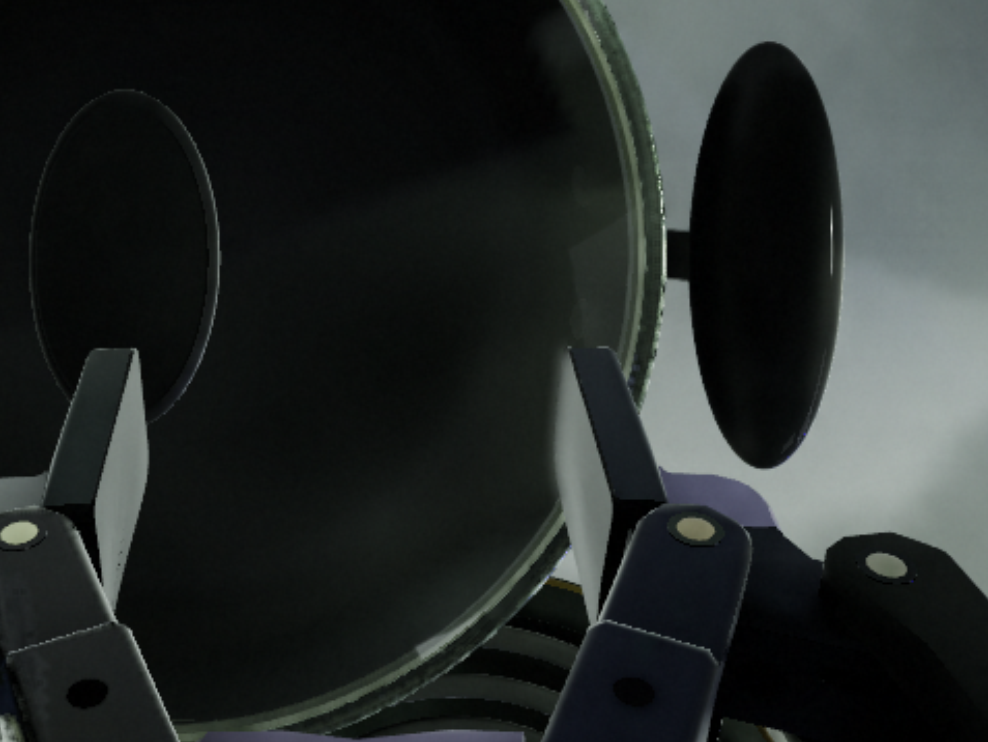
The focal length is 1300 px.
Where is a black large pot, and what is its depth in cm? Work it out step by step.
Position in the image: (781, 326)
Opposite edges: (756, 44), (756, 467)
Span in the image = 467 - 44 = 423 px
True span ≈ 9.9 cm
Depth = focal length * true span / span in the image = 1300 * 9.9 / 423 = 30.4 cm
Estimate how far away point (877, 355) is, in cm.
42.3
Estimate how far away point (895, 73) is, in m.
0.42
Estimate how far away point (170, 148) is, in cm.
24.0
